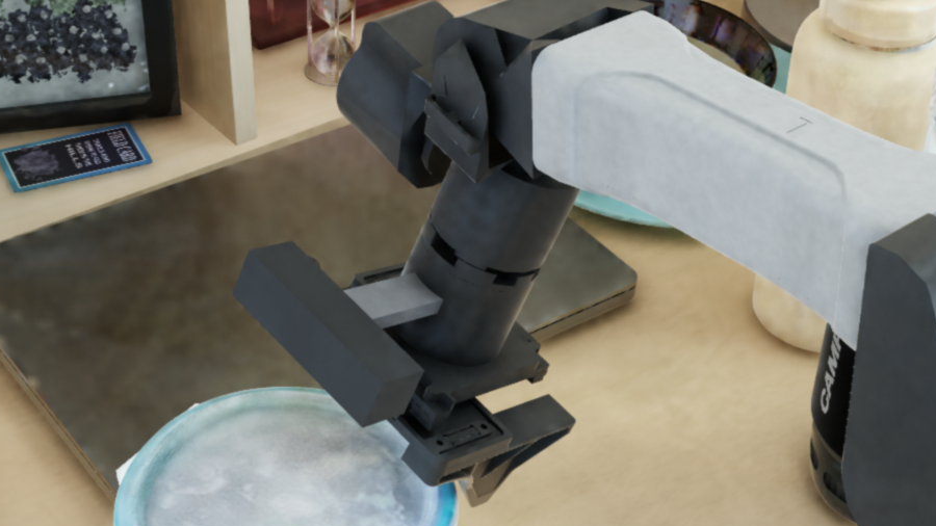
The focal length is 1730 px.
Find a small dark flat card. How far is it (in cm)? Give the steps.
Pixel: (66, 153)
Endpoints: (4, 172), (141, 141)
Size in the image = sqrt((141 - 4)^2 + (172 - 141)^2) = 140 px
Real size: about 9.1 cm
Depth = focal length * real size / size in the image = 1730 * 9.1 / 140 = 112.5 cm
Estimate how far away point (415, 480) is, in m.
0.858
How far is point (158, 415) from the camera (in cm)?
96.5
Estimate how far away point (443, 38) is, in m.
0.709
